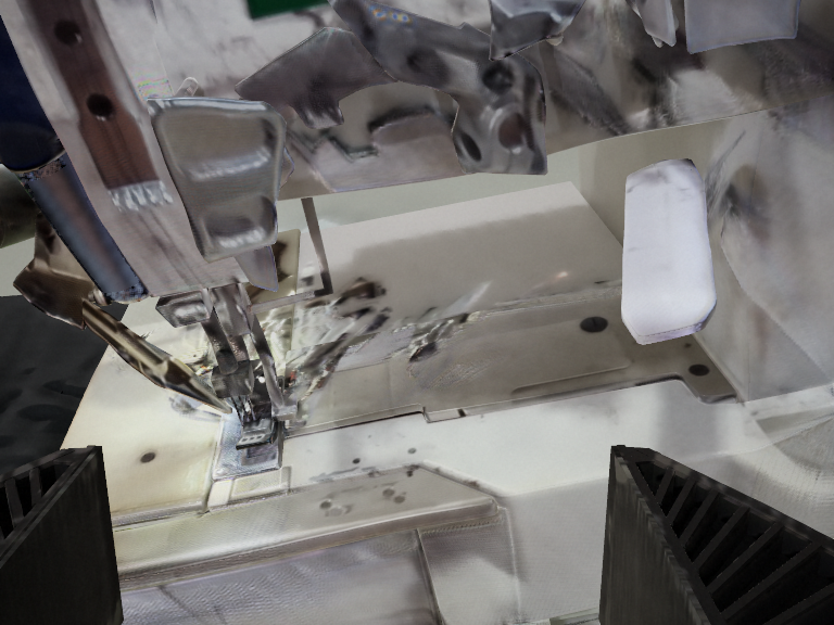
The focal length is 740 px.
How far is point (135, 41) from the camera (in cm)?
20.3
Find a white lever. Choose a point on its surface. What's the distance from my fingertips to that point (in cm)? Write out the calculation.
Where the fingertips would meet: pixel (363, 500), depth: about 10.2 cm
White lever: pixel (662, 302), depth: about 17.2 cm
Ahead = object depth - fingertip depth = 17.2 - 10.2 = 7.0 cm
Right of the fingertips: about 6.5 cm
Down from the fingertips: about -2.8 cm
Straight-line distance = sqrt(ahead^2 + right^2 + down^2) = sqrt(7.0^2 + 6.5^2 + (-2.8)^2) = 10.0 cm
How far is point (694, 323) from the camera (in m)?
0.165
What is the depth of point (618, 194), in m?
0.412
